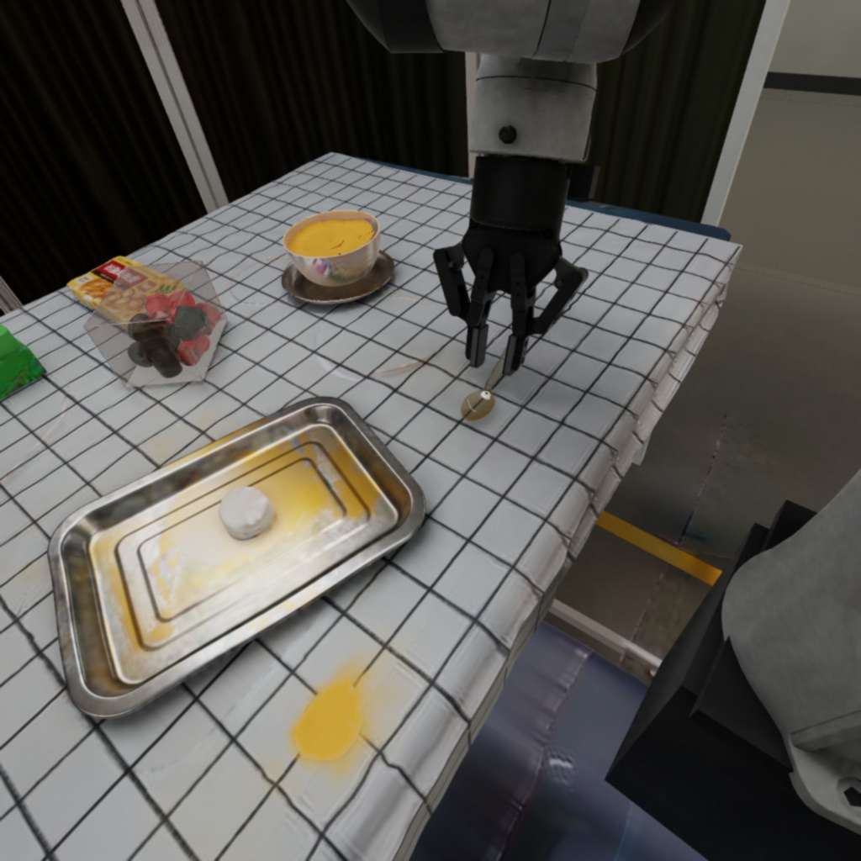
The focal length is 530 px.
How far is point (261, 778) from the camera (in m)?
0.297
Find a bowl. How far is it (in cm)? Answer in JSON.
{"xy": [345, 265], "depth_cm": 59.1}
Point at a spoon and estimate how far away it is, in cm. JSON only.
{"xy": [473, 402], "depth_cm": 48.7}
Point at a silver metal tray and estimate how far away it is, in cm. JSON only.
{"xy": [324, 470], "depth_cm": 44.5}
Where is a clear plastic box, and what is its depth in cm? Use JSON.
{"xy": [163, 321], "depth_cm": 48.8}
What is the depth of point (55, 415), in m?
0.526
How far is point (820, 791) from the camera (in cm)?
25.6
